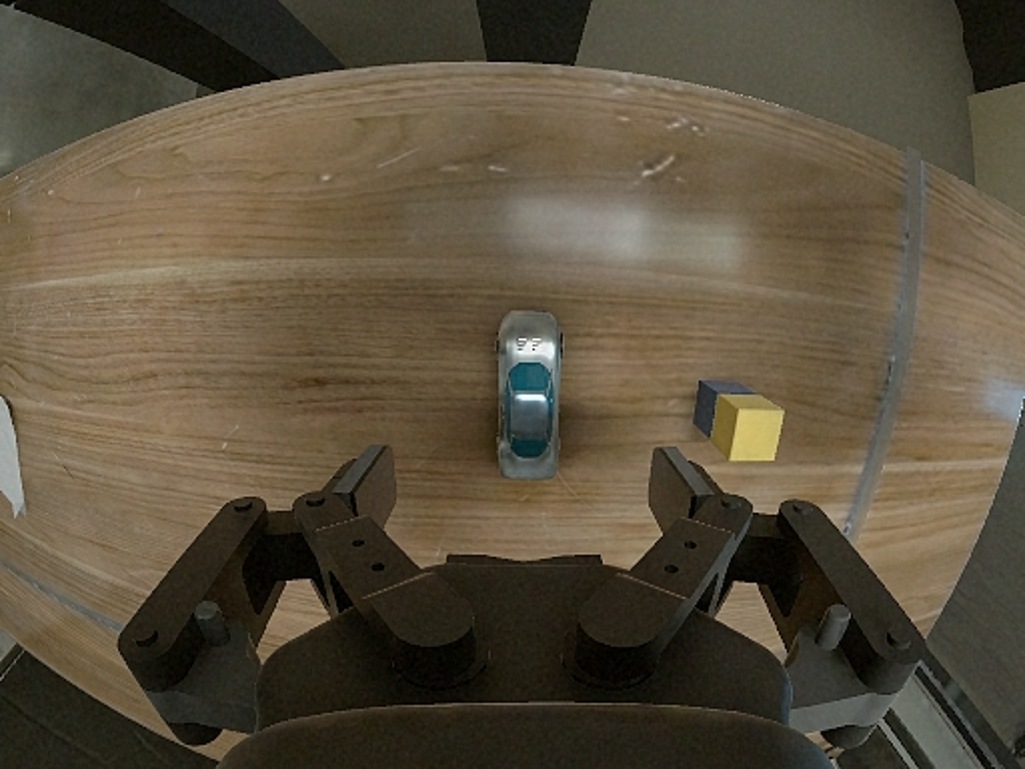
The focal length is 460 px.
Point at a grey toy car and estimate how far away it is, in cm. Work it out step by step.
Location: (529, 343)
Edges: (529, 310), (529, 478)
Span in pixels = 478 - 310 = 168 px
Physical span ≈ 8.7 cm
Distance = focal length × physical span / span in pixels = 460 × 8.7 / 168 = 23.8 cm
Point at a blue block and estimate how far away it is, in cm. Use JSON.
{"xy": [705, 415], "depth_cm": 22.6}
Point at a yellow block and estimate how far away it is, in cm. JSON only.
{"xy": [743, 417], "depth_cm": 19.0}
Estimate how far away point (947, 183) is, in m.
0.197
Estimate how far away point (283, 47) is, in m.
0.578
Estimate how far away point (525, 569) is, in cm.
8.2
